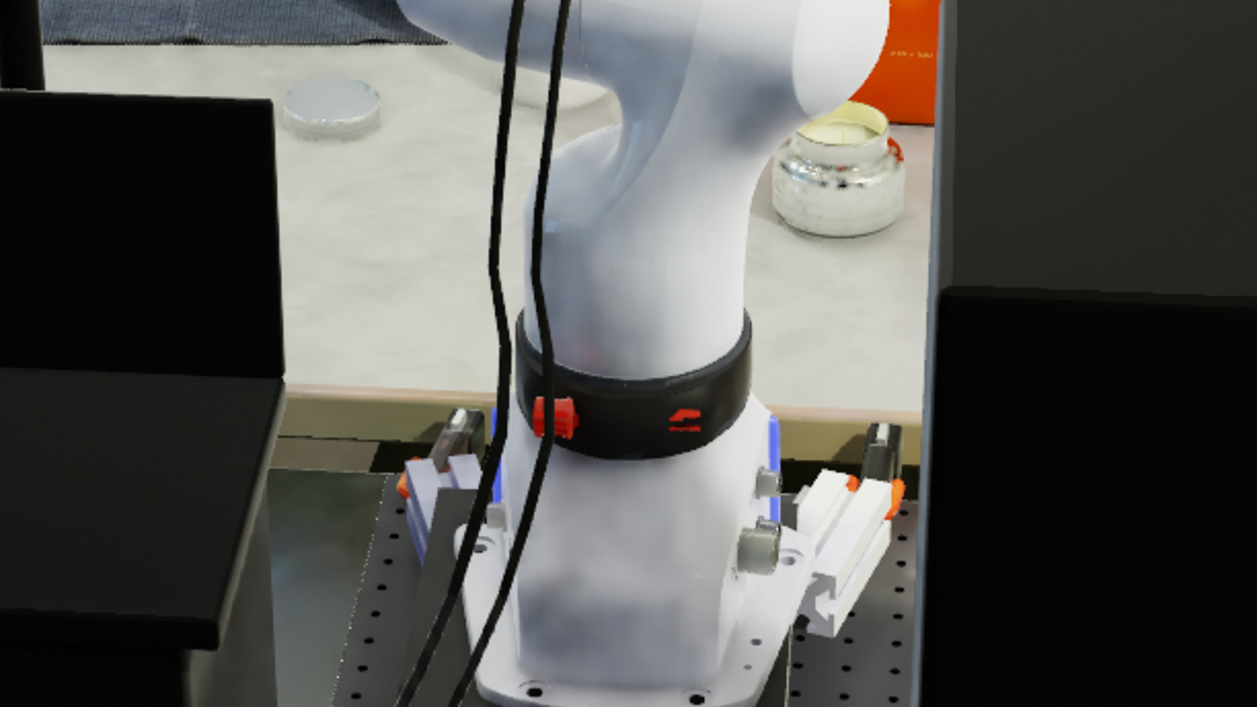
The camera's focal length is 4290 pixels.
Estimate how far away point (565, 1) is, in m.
1.99
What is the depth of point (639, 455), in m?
2.12
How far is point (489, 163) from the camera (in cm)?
271.7
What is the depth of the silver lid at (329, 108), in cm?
272.6
